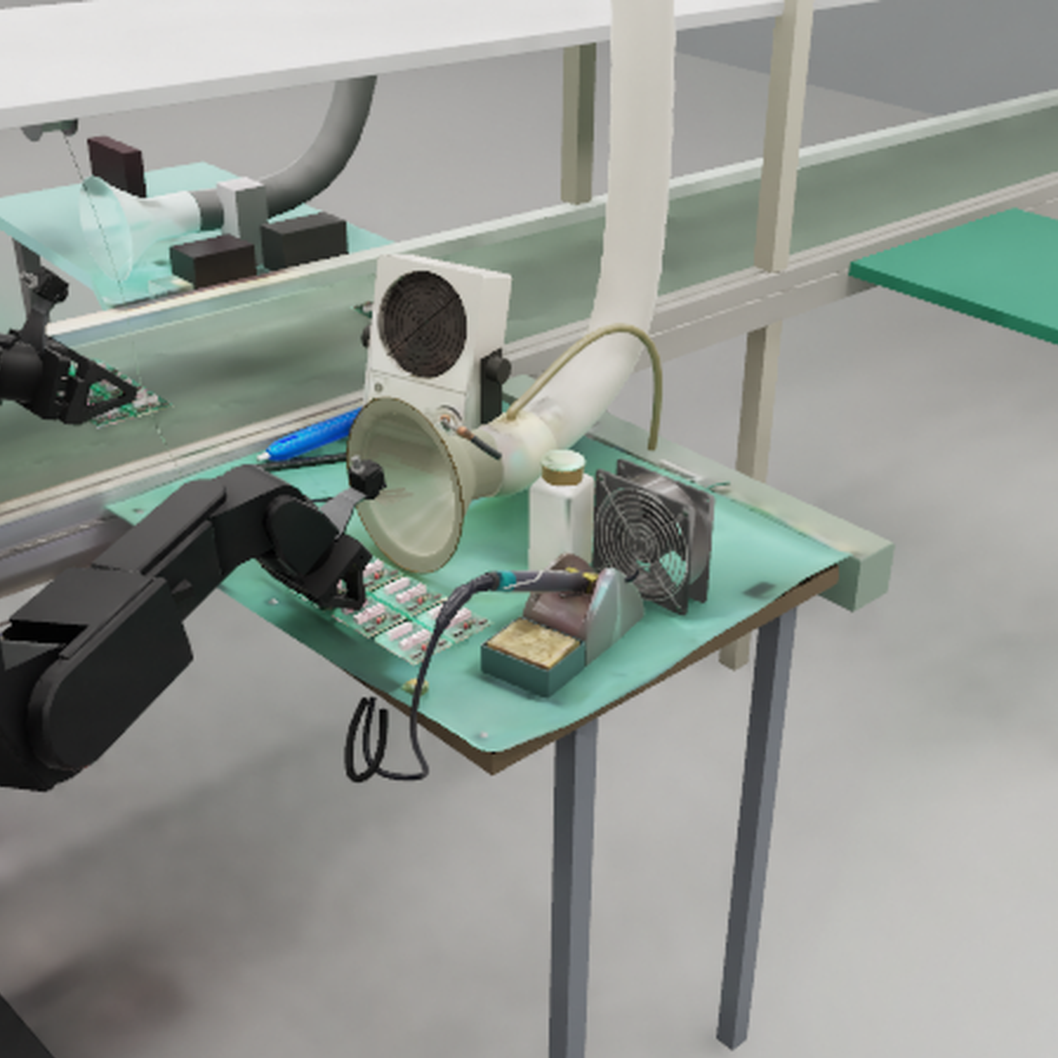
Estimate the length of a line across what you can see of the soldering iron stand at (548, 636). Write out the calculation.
True size ≈ 14.8 cm
Edge pixels: (505, 680), (616, 570)
Apparent size = √((616 − 505)² + (680 − 570)²) = 156 px
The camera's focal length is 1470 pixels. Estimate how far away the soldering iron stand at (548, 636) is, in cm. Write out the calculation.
Depth = focal length × true size ÷ apparent size = 1470 × 14.8 ÷ 156 = 139.5 cm
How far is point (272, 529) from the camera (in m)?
1.288
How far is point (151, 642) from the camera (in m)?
1.121
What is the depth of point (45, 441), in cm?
176.0
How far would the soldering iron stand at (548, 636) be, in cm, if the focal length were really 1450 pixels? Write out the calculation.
Depth = focal length × true size ÷ apparent size = 1450 × 14.8 ÷ 156 = 137.6 cm
